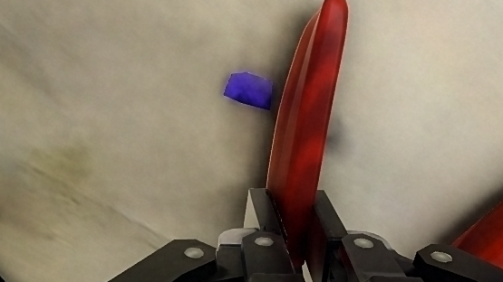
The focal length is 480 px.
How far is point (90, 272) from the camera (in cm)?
19.0
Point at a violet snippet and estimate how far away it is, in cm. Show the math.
Position in the image: (249, 89)
Edges: (228, 81), (270, 97)
Apparent size = sqrt((270 - 228)^2 + (97 - 81)^2) = 45 px
Actual size ≈ 1.5 cm
Distance from the camera = focal length * actual size / apparent size = 480 * 1.5 / 45 = 16.0 cm
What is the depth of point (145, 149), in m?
0.17
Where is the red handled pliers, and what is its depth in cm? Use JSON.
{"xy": [332, 19], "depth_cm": 13.3}
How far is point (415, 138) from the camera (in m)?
0.17
